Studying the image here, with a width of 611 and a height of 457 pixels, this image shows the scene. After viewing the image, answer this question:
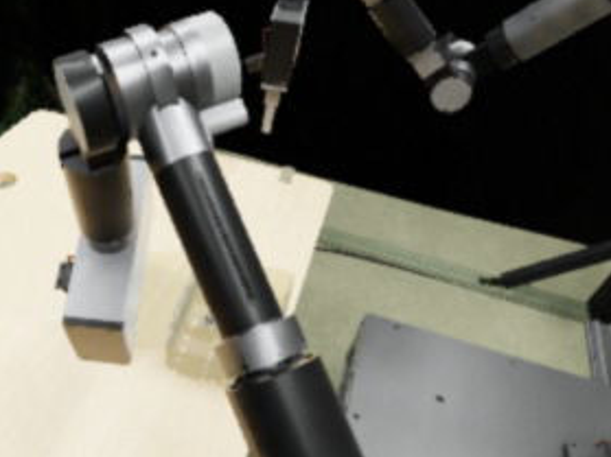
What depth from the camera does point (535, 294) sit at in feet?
6.19

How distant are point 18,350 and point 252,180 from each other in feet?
1.70

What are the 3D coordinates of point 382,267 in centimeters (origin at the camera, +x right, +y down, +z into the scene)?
(21.9, 14.0, 186.2)

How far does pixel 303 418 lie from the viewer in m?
0.25

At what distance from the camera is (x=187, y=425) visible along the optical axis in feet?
1.78

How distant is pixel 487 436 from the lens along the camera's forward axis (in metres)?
0.92

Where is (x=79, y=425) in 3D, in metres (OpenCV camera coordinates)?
(-0.237, 0.206, 0.508)

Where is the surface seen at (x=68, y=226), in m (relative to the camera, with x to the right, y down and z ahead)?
(-0.358, -0.006, 0.758)

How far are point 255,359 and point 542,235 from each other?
2.12 meters

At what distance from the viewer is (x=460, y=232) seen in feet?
6.97

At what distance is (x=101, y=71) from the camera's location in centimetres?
26.2

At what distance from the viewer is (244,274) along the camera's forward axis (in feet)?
0.88

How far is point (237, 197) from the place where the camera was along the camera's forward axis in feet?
2.99

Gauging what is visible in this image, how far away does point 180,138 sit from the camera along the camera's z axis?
27.6cm

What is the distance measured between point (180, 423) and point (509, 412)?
634mm
